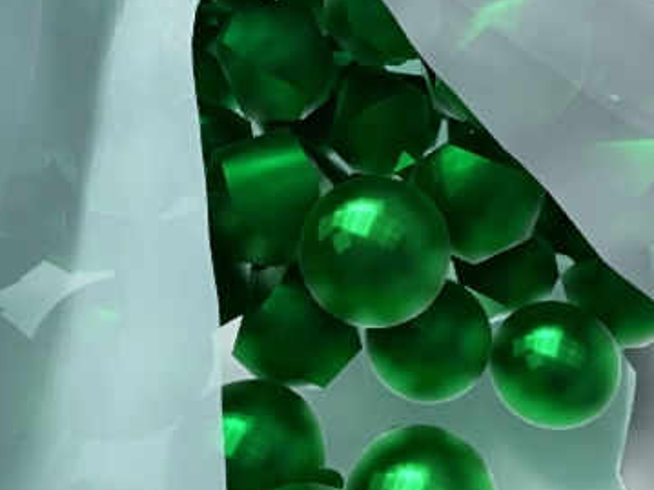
Prompt: With the gripper opened to 7 centimetres, will the green bauble at pixel (383, 263) fit between the fingers? Yes or no?
Response: yes

Prompt: What's the camera's distance to the green bauble at pixel (383, 263), in centimetres?
Response: 10.5

